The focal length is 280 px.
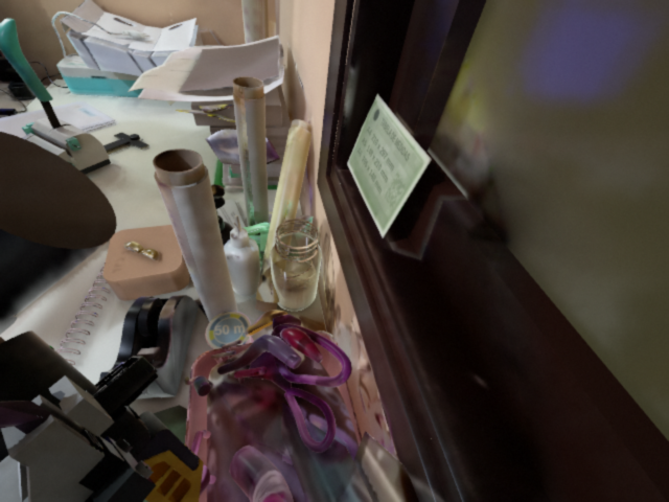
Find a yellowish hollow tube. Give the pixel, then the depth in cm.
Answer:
(301, 139), 40.3 cm

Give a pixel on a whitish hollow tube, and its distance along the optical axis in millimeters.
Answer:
(194,189), 219 millimeters

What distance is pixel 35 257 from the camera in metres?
0.101

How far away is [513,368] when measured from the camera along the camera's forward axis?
14.8cm

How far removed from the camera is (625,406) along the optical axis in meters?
0.109

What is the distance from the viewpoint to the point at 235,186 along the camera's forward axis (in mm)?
601

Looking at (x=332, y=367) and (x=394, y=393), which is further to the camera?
(x=332, y=367)

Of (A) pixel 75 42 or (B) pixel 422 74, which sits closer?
(B) pixel 422 74

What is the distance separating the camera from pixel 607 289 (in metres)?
0.116

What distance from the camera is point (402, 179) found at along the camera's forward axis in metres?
0.208

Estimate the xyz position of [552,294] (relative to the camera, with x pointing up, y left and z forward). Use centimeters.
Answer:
(-2.1, -10.7, 13.8)

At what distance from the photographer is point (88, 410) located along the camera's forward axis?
0.086 meters

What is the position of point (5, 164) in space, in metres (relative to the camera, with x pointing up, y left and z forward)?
(0.032, 0.122, 0.105)

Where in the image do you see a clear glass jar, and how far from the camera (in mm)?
[297, 263], 349 mm

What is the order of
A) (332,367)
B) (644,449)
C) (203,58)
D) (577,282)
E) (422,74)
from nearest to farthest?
(644,449), (577,282), (422,74), (332,367), (203,58)

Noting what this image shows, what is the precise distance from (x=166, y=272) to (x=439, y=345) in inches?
14.32

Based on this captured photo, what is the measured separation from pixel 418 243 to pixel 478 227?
0.060 m

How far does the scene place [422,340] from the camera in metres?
0.180

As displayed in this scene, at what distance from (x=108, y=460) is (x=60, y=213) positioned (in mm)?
92
